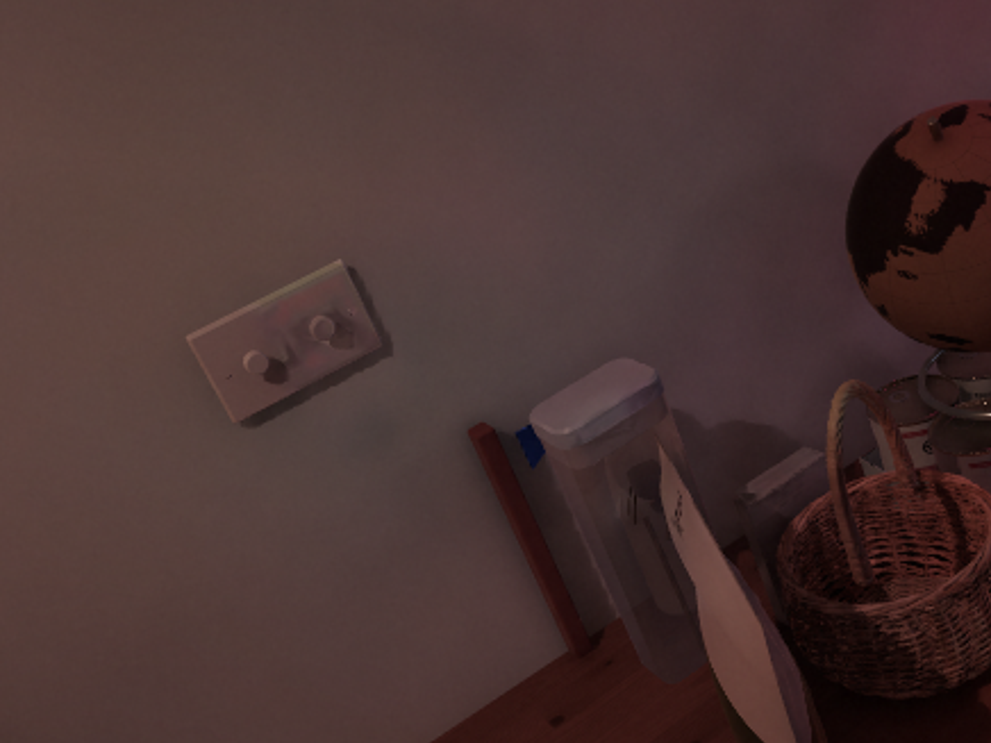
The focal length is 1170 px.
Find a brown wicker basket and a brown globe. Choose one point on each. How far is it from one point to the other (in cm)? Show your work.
Brown wicker basket: at (987, 591), depth ≈ 98.3 cm
Brown globe: at (973, 273), depth ≈ 103.7 cm
Difference across the image ≈ 27.1 cm
Depth difference = 103.7 − 98.3 = 5.4 cm
Straight-line distance = √(difference across the image² + depth difference²) = √(27.1² + 5.4²) = 27.6 cm
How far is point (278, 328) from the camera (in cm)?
103.0
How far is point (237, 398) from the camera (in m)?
1.03
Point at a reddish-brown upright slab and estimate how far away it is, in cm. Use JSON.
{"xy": [496, 455], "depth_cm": 113.0}
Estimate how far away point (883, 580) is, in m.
1.17
